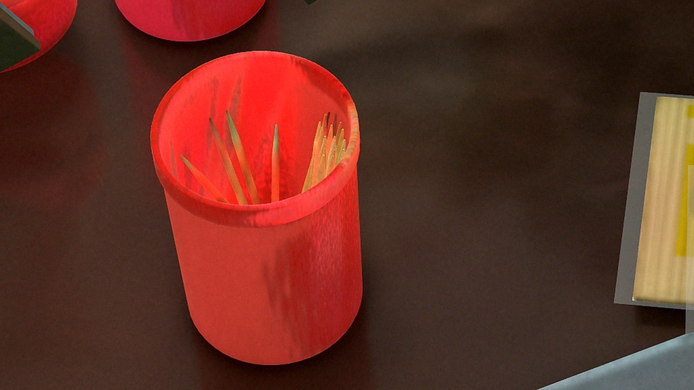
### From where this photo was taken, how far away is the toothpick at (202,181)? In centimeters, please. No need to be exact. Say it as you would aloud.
Sixty-seven centimetres

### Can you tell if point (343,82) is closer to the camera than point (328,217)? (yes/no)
No

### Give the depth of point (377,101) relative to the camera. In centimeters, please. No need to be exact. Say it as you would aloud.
Seventy-four centimetres

